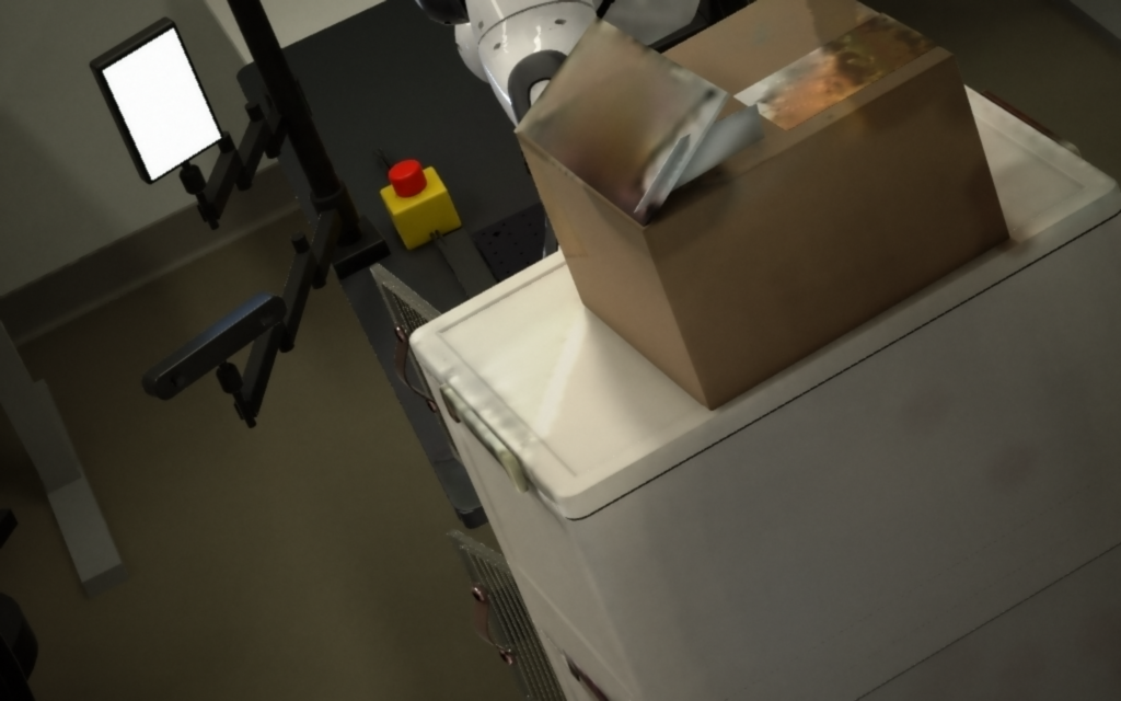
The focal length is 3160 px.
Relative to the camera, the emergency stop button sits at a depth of 3.71 metres.
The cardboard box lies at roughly 2.16 metres from the camera.
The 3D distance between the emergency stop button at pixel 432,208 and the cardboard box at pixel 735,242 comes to 1.57 metres.
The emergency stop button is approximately 0.07 metres in width.
